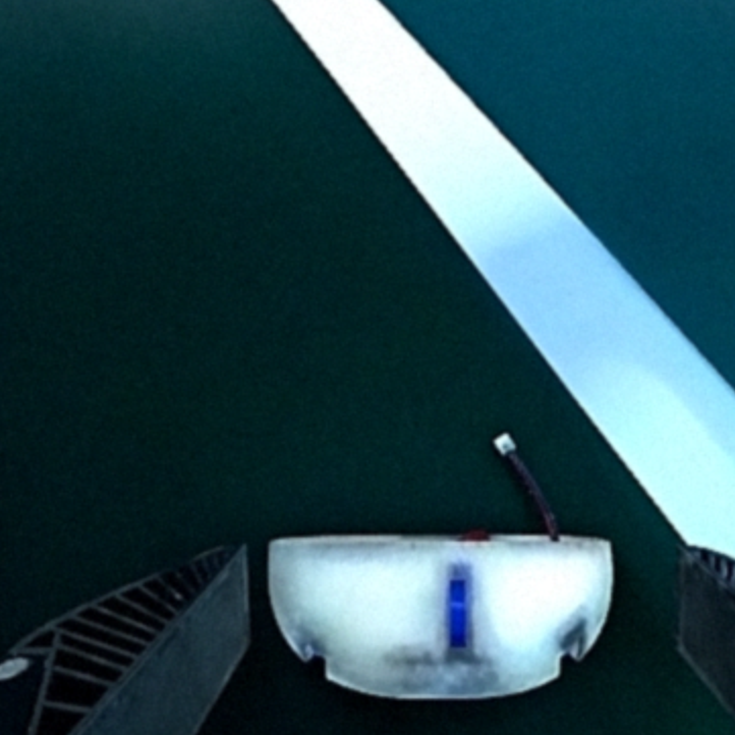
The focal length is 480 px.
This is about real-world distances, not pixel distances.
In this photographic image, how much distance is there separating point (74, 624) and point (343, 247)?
0.151 m

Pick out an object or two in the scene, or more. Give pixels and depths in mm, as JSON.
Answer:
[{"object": "white strip", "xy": [670, 426], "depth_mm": 157}, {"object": "white shell", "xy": [341, 609], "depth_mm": 126}]

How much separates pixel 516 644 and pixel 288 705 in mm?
70

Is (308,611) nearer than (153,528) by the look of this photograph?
Yes

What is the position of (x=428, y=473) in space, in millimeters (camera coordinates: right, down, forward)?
(25, 35, 163)

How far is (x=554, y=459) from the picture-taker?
15.8cm

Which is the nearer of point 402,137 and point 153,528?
point 153,528

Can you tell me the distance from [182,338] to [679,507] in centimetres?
19.0

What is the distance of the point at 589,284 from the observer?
183 mm

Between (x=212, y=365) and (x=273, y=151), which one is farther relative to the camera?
(x=273, y=151)

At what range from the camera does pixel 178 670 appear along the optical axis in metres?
0.094

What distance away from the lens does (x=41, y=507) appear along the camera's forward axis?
178mm

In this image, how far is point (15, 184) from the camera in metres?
0.239

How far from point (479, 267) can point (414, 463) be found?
0.086m

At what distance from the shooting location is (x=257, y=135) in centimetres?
23.5

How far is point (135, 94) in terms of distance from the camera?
0.835ft

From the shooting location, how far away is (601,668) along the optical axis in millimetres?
134

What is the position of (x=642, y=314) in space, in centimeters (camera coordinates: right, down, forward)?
(11.4, -2.2, 17.5)
